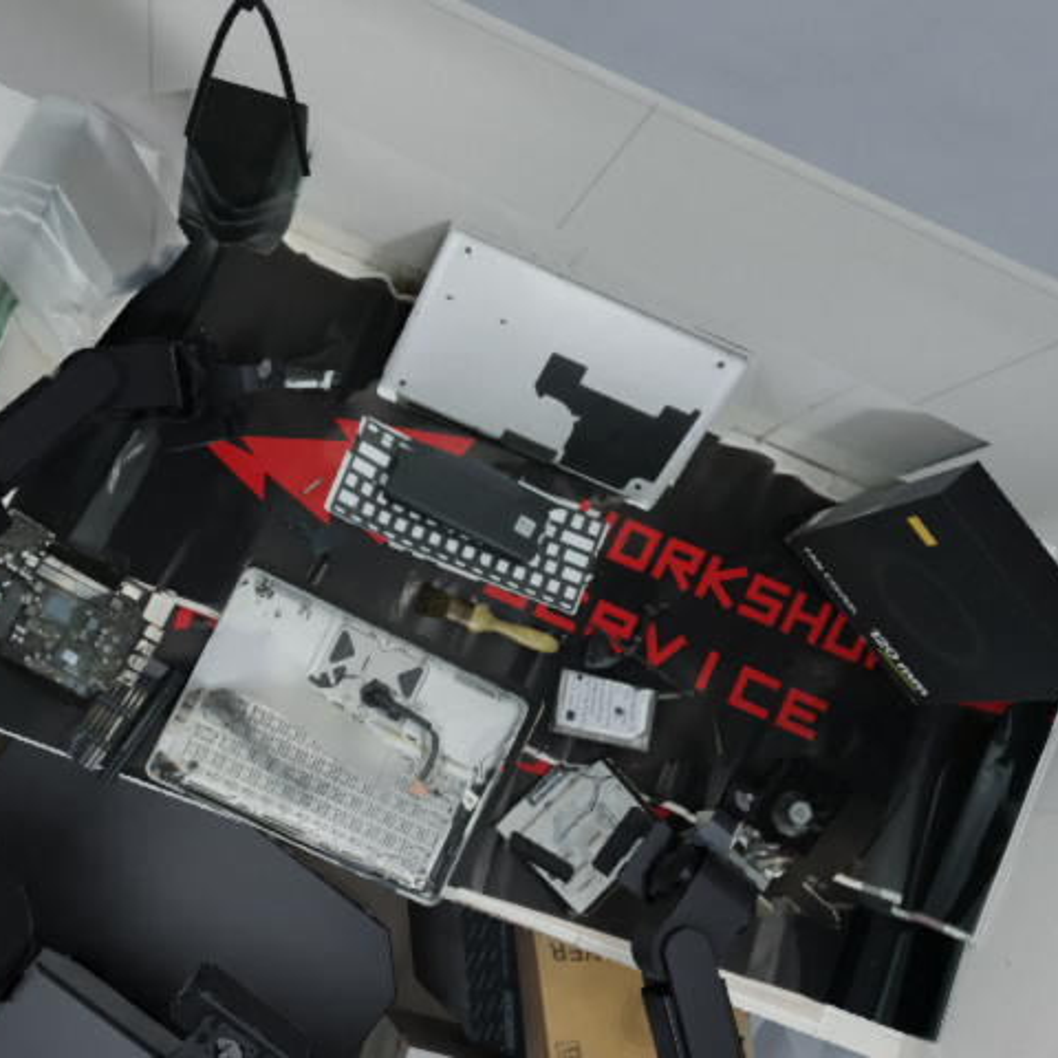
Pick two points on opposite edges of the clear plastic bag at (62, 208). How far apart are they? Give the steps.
Physical size: about 20.4 cm
Opposite edges: (22, 137), (121, 310)
Apparent size = sqrt((121 - 22)^2 + (310 - 137)^2) = 199 px
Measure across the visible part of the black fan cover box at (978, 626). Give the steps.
Physical size: about 25.2 cm
Opposite edges: (876, 493), (1035, 700)
Apparent size = sqrt((1035 - 876)^2 + (700 - 493)^2) = 261 px
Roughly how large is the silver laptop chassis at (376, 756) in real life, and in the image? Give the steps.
Physical size: about 33.2 cm
Opposite edges: (193, 668), (482, 808)
Apparent size = sqrt((482 - 193)^2 + (808 - 668)^2) = 321 px
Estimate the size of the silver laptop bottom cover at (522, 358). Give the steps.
Physical size: about 33.4 cm
Opposite edges: (412, 309), (701, 438)
Apparent size = sqrt((701 - 412)^2 + (438 - 309)^2) = 316 px
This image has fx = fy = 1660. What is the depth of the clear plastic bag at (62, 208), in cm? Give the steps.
Depth = focal length * physical size / apparent size = 1660 * 20.4 / 199 = 170.2 cm
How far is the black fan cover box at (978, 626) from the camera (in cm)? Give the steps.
Depth = focal length * physical size / apparent size = 1660 * 25.2 / 261 = 160.3 cm
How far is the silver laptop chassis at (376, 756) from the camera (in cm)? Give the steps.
Depth = focal length * physical size / apparent size = 1660 * 33.2 / 321 = 171.7 cm
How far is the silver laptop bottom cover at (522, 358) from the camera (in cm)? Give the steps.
Depth = focal length * physical size / apparent size = 1660 * 33.4 / 316 = 175.5 cm
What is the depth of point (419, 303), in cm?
170.3
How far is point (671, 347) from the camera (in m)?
1.705
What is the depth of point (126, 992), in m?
2.128
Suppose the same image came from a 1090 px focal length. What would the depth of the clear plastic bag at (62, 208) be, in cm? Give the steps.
Depth = focal length * physical size / apparent size = 1090 * 20.4 / 199 = 111.7 cm
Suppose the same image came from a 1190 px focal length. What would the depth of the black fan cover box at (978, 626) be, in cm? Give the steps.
Depth = focal length * physical size / apparent size = 1190 * 25.2 / 261 = 114.9 cm
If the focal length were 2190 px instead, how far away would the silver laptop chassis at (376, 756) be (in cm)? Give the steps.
Depth = focal length * physical size / apparent size = 2190 * 33.2 / 321 = 226.5 cm
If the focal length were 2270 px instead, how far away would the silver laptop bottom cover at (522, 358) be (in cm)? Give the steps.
Depth = focal length * physical size / apparent size = 2270 * 33.4 / 316 = 239.9 cm
